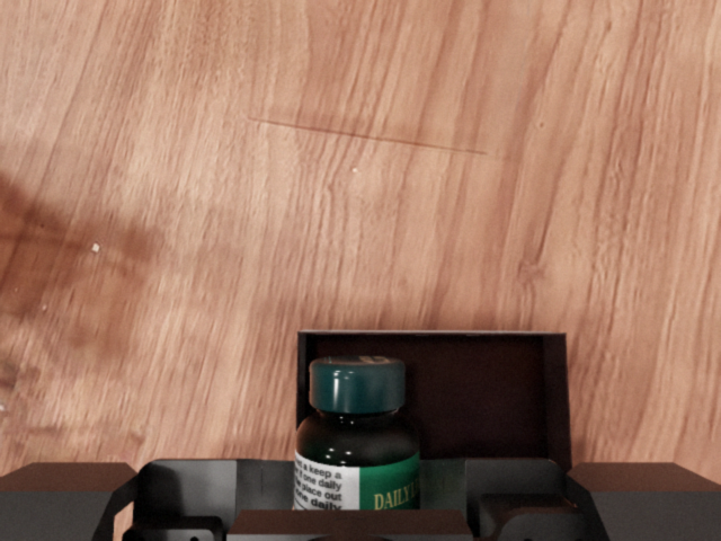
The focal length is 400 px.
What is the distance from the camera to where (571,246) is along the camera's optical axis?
0.209m

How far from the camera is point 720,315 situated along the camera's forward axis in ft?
0.672

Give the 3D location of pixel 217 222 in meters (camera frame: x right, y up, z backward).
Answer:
(-0.075, 0.025, -0.210)

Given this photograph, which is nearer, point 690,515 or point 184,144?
point 690,515

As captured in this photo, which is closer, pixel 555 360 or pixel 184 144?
pixel 555 360

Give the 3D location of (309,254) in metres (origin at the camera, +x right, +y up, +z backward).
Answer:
(-0.027, 0.009, -0.208)

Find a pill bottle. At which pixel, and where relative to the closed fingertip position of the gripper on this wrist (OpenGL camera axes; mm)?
(350, 445), offset (-1, 30, 42)

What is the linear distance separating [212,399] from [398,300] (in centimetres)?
10.6

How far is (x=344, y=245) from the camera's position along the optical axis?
0.209 metres

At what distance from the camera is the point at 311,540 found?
0.077 meters

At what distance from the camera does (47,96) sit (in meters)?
0.218

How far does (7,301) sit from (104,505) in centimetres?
17.5

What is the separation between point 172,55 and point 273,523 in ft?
0.774

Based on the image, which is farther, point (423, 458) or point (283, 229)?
point (283, 229)

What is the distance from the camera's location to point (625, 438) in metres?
0.198

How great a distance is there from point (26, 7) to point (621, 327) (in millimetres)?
367

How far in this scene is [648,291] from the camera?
0.676 feet

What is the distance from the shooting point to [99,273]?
0.207 meters
